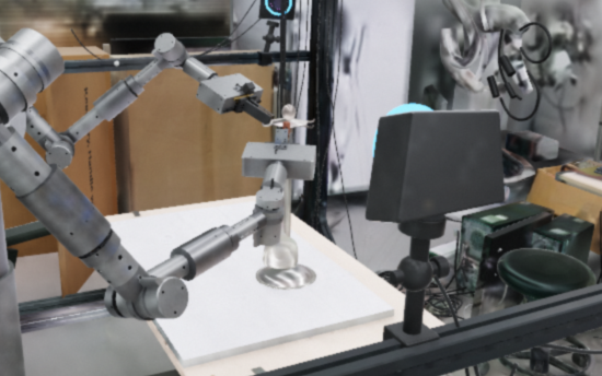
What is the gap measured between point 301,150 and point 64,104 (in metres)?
1.666

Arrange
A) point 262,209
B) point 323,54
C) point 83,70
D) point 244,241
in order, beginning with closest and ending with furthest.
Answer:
point 262,209 → point 244,241 → point 83,70 → point 323,54

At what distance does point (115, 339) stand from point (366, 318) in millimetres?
1447

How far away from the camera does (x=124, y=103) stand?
5.802ft

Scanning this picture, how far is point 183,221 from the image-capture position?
6.988 feet

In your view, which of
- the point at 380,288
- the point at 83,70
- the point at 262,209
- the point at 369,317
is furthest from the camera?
the point at 83,70

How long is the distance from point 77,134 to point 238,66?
72.52 inches

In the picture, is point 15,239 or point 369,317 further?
point 15,239

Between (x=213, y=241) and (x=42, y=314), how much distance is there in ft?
6.199

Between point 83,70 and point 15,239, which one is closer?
point 15,239

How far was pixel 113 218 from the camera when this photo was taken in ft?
7.198

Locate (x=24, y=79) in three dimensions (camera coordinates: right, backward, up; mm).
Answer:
(-341, -893, 135)

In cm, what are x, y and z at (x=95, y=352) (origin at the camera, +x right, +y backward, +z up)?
(-75.6, -266.1, -60.7)

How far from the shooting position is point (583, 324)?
922mm

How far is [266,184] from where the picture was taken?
137.6cm

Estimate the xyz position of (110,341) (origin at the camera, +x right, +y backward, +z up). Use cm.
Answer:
(-72.4, -273.5, -58.3)

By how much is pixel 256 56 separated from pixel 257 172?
151.3cm

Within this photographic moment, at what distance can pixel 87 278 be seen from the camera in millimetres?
3217

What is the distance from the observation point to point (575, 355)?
8.615 ft

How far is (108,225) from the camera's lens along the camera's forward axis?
0.991 m

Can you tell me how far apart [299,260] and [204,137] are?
180.5 centimetres

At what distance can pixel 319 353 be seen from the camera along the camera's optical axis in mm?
1499

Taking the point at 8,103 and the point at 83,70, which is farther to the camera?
the point at 83,70
